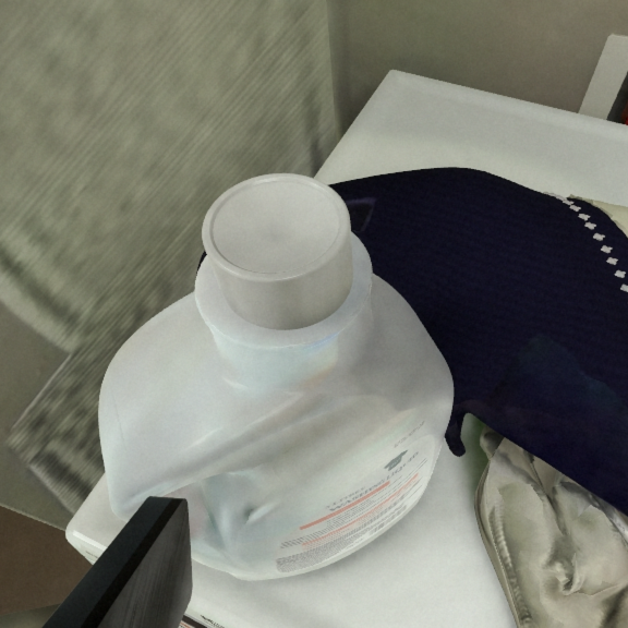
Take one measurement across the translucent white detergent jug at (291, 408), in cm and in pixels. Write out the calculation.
Physical size ≈ 15.0 cm
Opposite edges: (100, 439), (453, 383)
Apparent size = √((453 − 100)² + (439 − 383)²) = 357 px
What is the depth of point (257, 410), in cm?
18.2
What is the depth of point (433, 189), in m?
0.333
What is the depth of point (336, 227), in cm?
15.9
